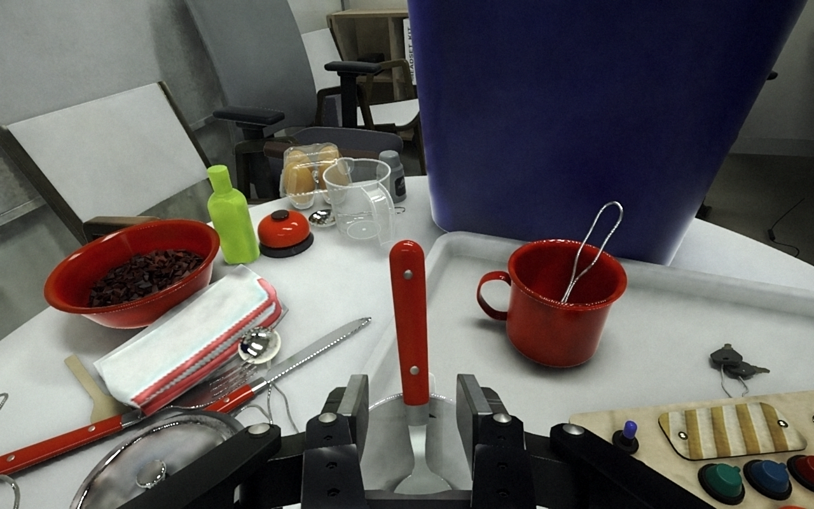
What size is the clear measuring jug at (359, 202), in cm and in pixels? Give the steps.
Real size ≈ 11.1 cm
Edge pixels: (355, 159), (364, 241)
Apparent size = √((364 - 355)² + (241 - 159)²) = 82 px
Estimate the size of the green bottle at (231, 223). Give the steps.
Real size ≈ 12.0 cm
Edge pixels: (216, 165), (242, 262)
Apparent size = √((242 - 216)² + (262 - 165)²) = 100 px
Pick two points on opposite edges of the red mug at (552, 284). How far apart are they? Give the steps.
Real size ≈ 11.0 cm
Edge pixels: (520, 352), (573, 241)
Apparent size = √((573 - 520)² + (352 - 241)²) = 123 px
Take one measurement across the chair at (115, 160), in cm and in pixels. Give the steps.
Real size ≈ 45.1 cm
Edge pixels: (35, 188), (194, 134)
Apparent size = √((194 - 35)² + (188 - 134)²) = 168 px
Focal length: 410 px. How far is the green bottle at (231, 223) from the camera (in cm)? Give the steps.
Distance = focal length × real size / apparent size = 410 × 12.0 / 100 = 49.2 cm
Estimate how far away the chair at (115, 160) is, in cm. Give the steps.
Distance = focal length × real size / apparent size = 410 × 45.1 / 168 = 110.1 cm
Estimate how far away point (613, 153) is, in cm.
37.4
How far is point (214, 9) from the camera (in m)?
1.317
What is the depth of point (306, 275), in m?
0.483
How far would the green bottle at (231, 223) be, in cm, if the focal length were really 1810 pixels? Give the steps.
Distance = focal length × real size / apparent size = 1810 × 12.0 / 100 = 217.2 cm
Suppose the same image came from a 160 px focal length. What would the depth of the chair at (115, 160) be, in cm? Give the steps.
Distance = focal length × real size / apparent size = 160 × 45.1 / 168 = 43.0 cm
